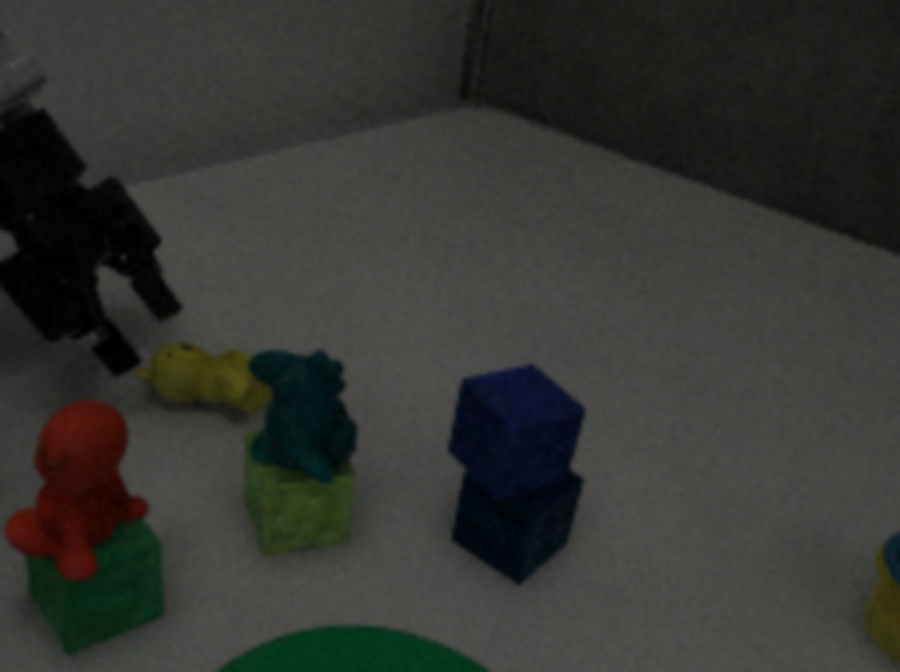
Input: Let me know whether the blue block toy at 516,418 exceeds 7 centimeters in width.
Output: Yes
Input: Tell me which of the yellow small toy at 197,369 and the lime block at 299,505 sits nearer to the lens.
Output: lime block
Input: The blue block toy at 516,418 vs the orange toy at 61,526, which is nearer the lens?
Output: orange toy
